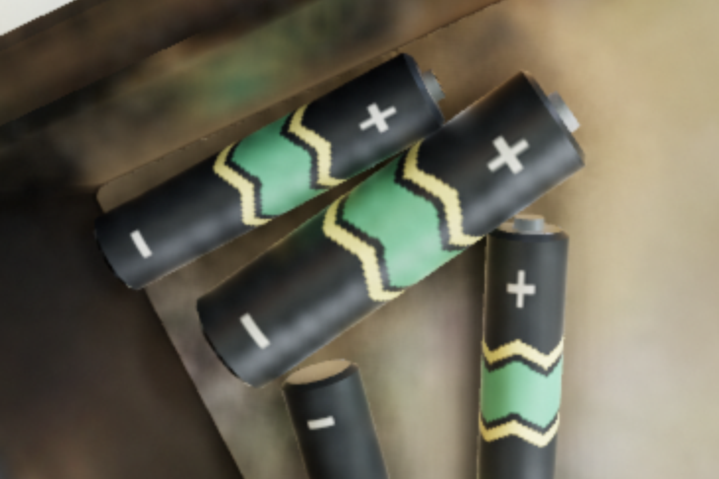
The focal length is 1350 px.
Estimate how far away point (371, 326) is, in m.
0.17
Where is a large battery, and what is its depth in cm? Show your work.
Location: (318, 306)
Edges: (215, 354), (566, 108)
Apparent size = sqrt((566 - 215)^2 + (354 - 108)^2) = 429 px
Physical size ≈ 4.8 cm
Distance = focal length * physical size / apparent size = 1350 * 4.8 / 429 = 15.1 cm
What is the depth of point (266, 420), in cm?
17.1
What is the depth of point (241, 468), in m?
0.17
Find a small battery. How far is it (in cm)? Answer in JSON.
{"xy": [509, 357], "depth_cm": 15.9}
